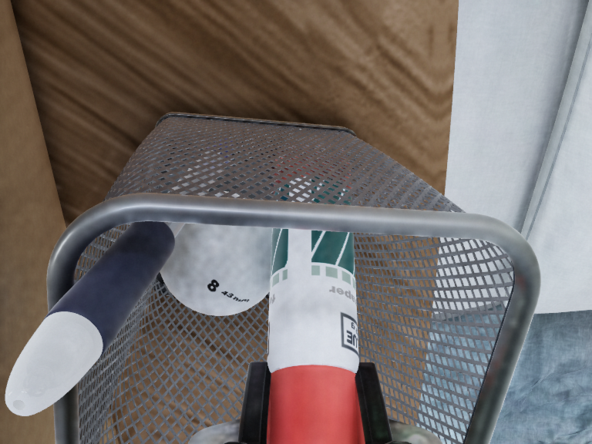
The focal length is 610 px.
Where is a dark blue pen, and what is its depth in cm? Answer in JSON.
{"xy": [85, 338], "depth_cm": 9.6}
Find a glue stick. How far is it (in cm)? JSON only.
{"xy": [298, 307], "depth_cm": 17.2}
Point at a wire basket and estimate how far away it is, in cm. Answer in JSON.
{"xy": [250, 144], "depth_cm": 17.1}
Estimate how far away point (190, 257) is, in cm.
19.1
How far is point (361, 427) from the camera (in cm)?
15.0
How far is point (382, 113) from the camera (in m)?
0.224
